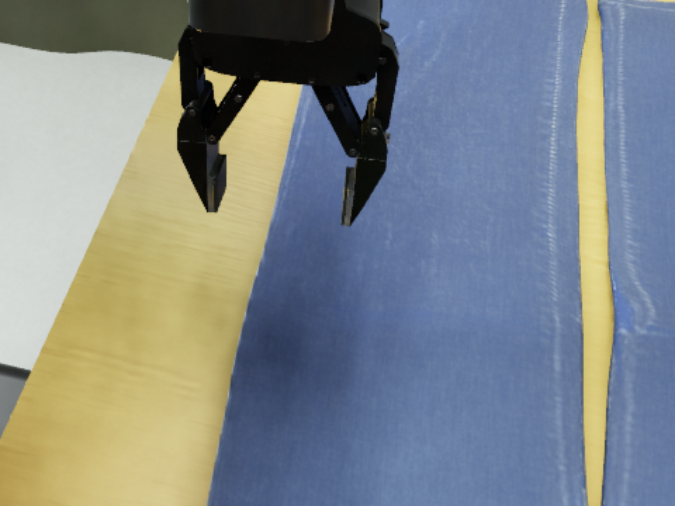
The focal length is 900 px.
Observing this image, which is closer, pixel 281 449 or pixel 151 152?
pixel 281 449

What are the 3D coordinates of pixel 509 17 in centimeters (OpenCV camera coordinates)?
(13.7, -18.7, 71.3)

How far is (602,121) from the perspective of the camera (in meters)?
0.672

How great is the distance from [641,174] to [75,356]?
1.331ft

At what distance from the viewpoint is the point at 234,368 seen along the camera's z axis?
1.789 ft

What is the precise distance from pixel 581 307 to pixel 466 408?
4.27 inches

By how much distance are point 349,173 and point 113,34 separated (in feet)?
4.214

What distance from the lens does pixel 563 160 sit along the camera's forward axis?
642 millimetres

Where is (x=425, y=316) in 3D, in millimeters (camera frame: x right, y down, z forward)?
(55, 40, 565)

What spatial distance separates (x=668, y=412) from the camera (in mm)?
545

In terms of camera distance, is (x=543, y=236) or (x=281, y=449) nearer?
(x=281, y=449)

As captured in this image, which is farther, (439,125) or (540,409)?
(439,125)

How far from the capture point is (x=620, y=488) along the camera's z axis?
522mm

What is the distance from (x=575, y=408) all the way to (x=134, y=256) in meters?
0.295

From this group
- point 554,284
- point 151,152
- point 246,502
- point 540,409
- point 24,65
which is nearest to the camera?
point 246,502

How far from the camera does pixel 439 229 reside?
1.985ft

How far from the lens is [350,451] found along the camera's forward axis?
522 millimetres

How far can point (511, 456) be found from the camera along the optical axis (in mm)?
525

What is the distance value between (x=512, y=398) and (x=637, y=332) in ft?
0.301

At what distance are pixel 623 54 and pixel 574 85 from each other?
0.192ft

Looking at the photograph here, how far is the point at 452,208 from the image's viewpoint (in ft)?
2.017

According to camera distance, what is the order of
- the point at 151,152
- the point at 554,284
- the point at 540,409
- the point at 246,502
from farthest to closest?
1. the point at 151,152
2. the point at 554,284
3. the point at 540,409
4. the point at 246,502

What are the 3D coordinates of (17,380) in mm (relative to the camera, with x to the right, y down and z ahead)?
(-371, 147, 1048)
